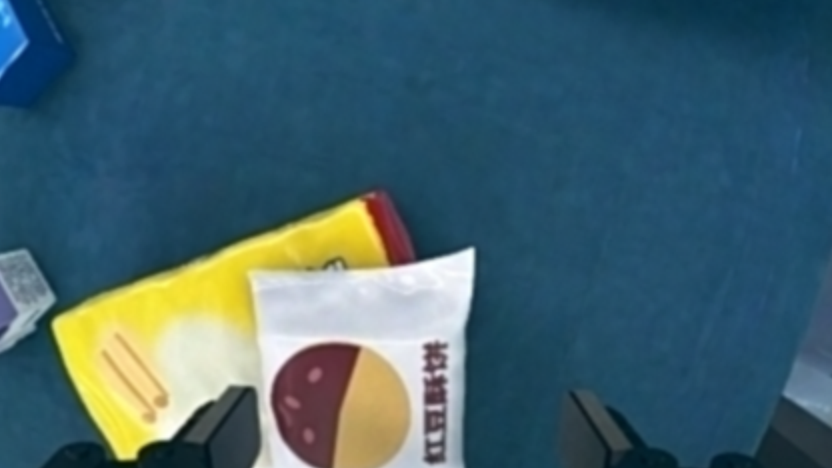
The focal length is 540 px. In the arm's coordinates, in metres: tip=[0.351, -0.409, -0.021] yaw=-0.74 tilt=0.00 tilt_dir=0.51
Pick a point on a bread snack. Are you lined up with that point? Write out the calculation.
Bread snack: at (343, 437)
Where the gripper would land: (411, 375)
Gap right in the picture ≈ -0.024 m
Gap up in the picture ≈ -0.024 m
Picture right, in the arm's axes = (cos(yaw), sin(yaw)) = (cos(-0.74), sin(-0.74)) = (0.738, -0.674)
Picture up, in the arm's axes = (-sin(yaw), cos(yaw)) = (0.674, 0.738)
Move = gap right × picture right + gap up × picture up = -0.024 × (0.738, -0.674) + (-0.024) × (0.674, 0.738) = (-0.034, -0.002) m
Goal = tip + move = (0.351, -0.409) + (-0.034, -0.002) = (0.317, -0.411) m
Length of the move = √((-0.034)² + (-0.002)²) = 0.034 m
Lined up (within 0.02 m)? 0.034 ≥ 0.02, so no
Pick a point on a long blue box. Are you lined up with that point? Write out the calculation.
Long blue box: at (5, 45)
Where the gripper would land: (411, 375)
Gap right in the picture ≈ -0.221 m
Gap up in the picture ≈ 0.142 m
Picture right, in the arm's axes = (cos(yaw), sin(yaw)) = (cos(-0.74), sin(-0.74)) = (0.738, -0.674)
Picture up, in the arm's axes = (-sin(yaw), cos(yaw)) = (0.674, 0.738)
Move = gap right × picture right + gap up × picture up = -0.221 × (0.738, -0.674) + 0.142 × (0.674, 0.738) = (-0.067, 0.254) m
Goal = tip + move = (0.351, -0.409) + (-0.067, 0.254) = (0.284, -0.155) m
Length of the move = √((-0.067)² + 0.254²) = 0.263 m
Lined up (within 0.02 m)? 0.263 ≥ 0.02, so no
